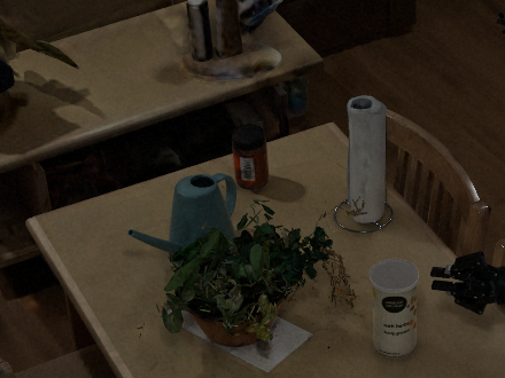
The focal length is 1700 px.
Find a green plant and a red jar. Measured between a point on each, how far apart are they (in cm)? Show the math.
Green plant: at (203, 270), depth ≈ 331.2 cm
Red jar: at (250, 167), depth ≈ 369.2 cm
Gap across the image ≈ 24.0 cm
Depth gap = 369.2 - 331.2 = 38.0 cm
Straight-line distance = √(gap across the image² + depth gap²) = √(24.0² + 38.0²) = 44.9 cm
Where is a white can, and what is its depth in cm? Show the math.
Position in the image: (387, 310)
Opposite edges: (373, 321), (416, 321)
Span in the image = 416 - 373 = 43 px
True span ≈ 8.3 cm
Distance = focal length × true span / span in the image = 1700 × 8.3 / 43 = 328.1 cm
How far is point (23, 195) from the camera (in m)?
4.731
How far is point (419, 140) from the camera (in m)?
3.677
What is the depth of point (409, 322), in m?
3.238
